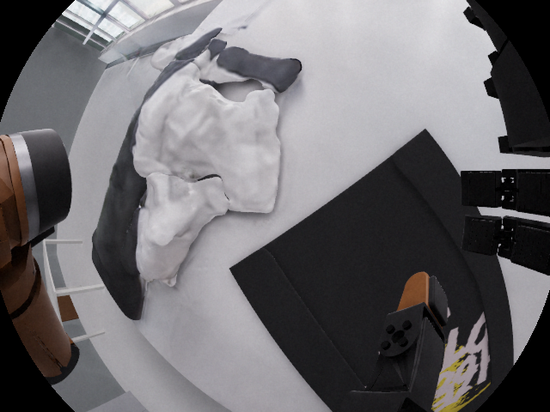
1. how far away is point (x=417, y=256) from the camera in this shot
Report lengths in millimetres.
About 169 mm
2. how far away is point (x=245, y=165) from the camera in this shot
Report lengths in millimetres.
About 234 mm
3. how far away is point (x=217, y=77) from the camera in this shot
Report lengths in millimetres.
About 258 mm
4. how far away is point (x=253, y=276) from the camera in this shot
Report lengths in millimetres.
About 226 mm
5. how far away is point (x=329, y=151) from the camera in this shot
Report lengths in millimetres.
About 215 mm
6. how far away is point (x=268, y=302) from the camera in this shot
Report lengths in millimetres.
About 218 mm
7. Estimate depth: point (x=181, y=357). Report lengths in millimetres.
About 271 mm
